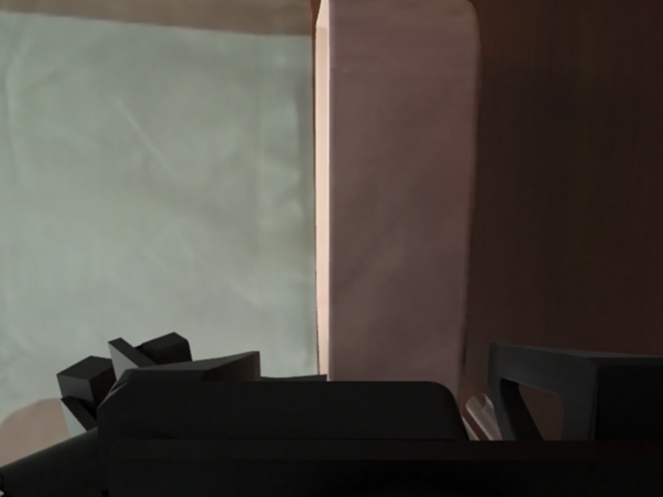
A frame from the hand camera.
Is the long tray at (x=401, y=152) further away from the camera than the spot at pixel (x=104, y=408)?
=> Yes
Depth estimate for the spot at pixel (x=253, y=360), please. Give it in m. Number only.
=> 0.197
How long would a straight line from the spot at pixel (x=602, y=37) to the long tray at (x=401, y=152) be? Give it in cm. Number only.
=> 10.4
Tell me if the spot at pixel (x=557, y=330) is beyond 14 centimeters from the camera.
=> Yes
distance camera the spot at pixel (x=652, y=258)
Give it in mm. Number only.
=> 222
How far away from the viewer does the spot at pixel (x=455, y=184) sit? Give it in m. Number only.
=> 0.191
